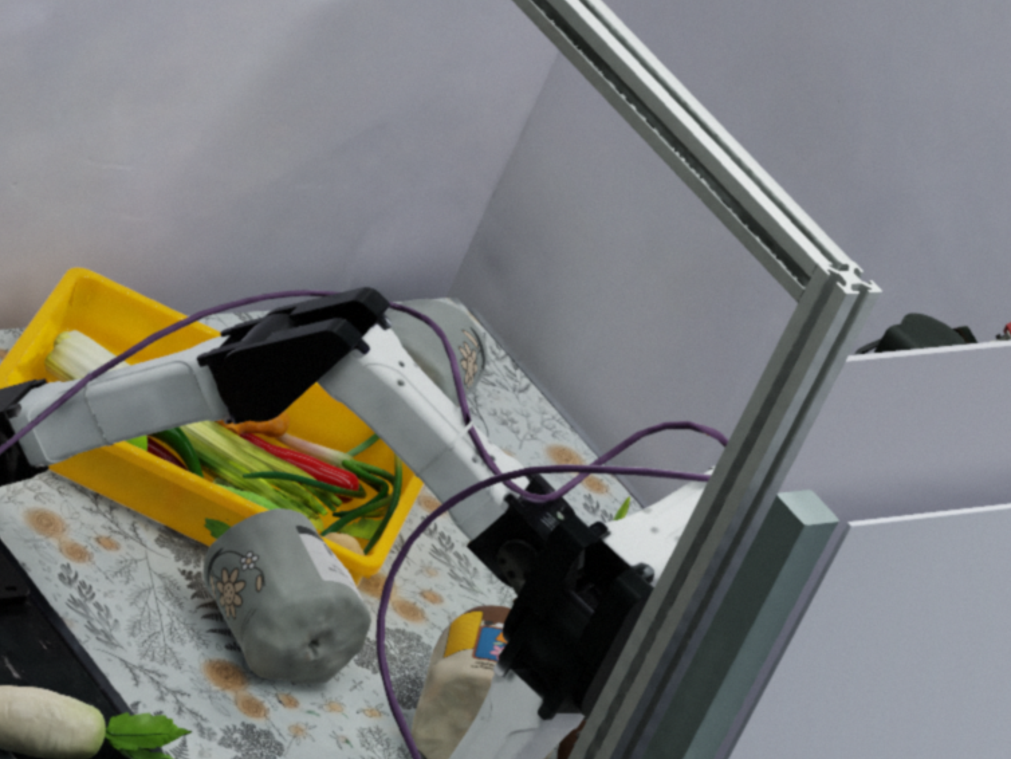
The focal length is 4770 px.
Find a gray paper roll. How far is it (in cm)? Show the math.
Position in the image: (294, 624)
Edges: (245, 519), (331, 679)
Size in the image = √((331 - 245)² + (679 - 519)²) = 182 px
True size ≈ 15.4 cm
Depth = focal length × true size / size in the image = 4770 × 15.4 / 182 = 403.6 cm
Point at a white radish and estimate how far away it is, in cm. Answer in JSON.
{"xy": [66, 718], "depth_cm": 380.4}
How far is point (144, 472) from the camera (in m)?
4.127
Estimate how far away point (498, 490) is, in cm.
378.9
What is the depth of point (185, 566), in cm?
411.8
